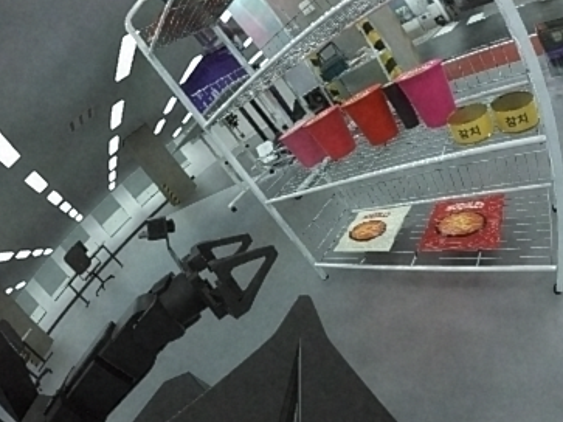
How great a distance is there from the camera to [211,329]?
106.4 centimetres

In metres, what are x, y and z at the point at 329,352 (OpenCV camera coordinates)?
(0.012, 0.034, 0.061)

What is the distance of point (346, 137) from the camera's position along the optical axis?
661mm

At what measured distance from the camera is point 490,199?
1.753 feet

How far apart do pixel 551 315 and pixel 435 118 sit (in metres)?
0.45

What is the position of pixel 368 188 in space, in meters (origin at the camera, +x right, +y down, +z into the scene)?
(0.386, -0.103, 1.200)

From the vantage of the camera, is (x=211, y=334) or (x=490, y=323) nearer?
(x=490, y=323)

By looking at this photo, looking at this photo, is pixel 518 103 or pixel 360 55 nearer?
pixel 518 103

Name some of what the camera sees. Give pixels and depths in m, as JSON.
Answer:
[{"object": "white noodle packet", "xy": [379, 230], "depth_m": 0.728}, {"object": "magenta container", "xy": [431, 96], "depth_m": 0.437}, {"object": "orange red container", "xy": [371, 104], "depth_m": 0.541}, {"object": "red noodle packet", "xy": [452, 219], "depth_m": 0.563}, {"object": "white wire rack", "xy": [200, 8], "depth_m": 0.565}]

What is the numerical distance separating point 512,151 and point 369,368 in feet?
2.80

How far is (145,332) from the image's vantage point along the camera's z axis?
0.27m

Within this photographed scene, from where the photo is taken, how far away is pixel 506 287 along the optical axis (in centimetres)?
43.3

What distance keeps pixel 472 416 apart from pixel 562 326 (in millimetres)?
232

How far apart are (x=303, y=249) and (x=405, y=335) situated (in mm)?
401

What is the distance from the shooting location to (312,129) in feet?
2.17

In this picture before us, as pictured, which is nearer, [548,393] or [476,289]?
[548,393]

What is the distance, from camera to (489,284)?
471 millimetres

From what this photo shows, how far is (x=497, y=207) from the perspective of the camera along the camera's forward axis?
1.645 feet
